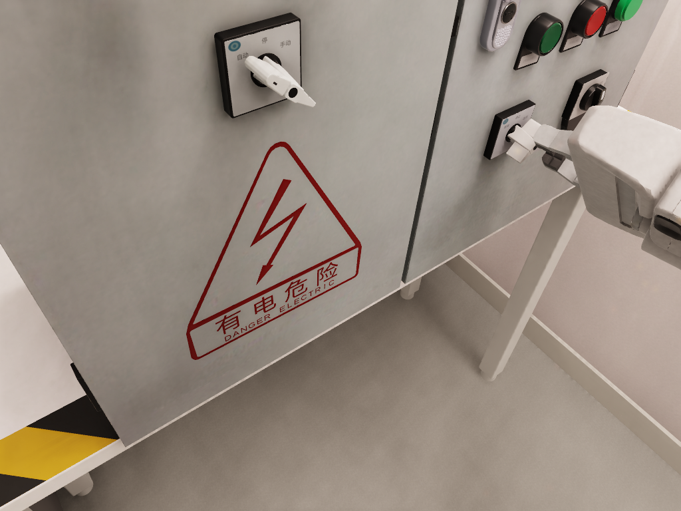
**Question:** Checking: how far is the spot at (435,240) from my camera right now?
**Answer:** 59.9 cm

**Question:** Checking: how far is the spot at (628,430) from my camera right now?
**Answer:** 134.7 cm

**Question:** Checking: how far is the spot at (114,184) from my camera right now?
**Answer:** 30.7 cm

**Question:** Checking: how far is the spot at (570,425) from my camera right now?
**Answer:** 135.0 cm

**Question:** Checking: how far is the spot at (324,494) from my camera right now?
**Answer:** 121.5 cm

**Question:** Checking: how far is the spot at (148,360) from my camera right now?
**Answer:** 42.6 cm

**Question:** Is the spot at (16,377) less than 30 cm away from where the picture was taken?
**Answer:** no

